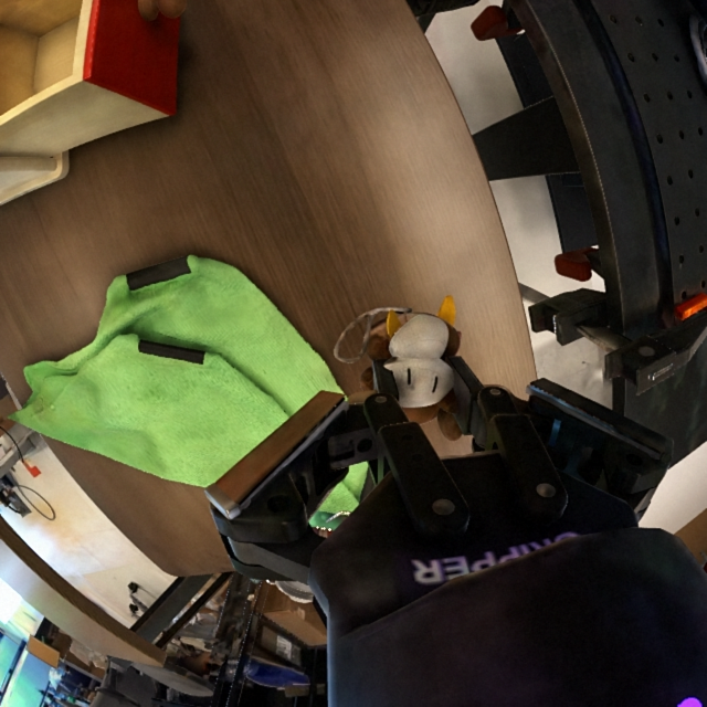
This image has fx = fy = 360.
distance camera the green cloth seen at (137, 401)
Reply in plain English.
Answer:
The depth is 229mm.
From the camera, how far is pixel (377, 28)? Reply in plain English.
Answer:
I'd say 150mm.
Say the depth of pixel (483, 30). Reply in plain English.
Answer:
I'd estimate 225mm.
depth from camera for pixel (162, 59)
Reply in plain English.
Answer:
Depth: 128mm.
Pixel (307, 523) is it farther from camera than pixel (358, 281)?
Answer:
No
